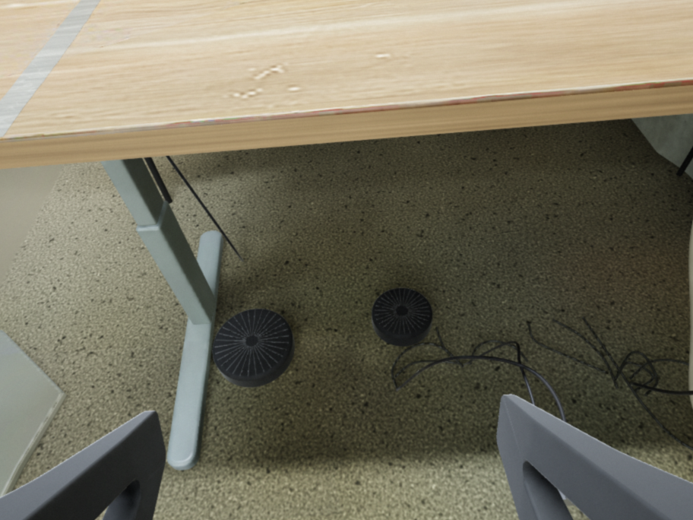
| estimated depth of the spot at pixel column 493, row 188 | 1.5 m |
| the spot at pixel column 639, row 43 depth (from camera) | 0.3 m |
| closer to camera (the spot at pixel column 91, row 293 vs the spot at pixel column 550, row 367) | the spot at pixel column 550, row 367 |
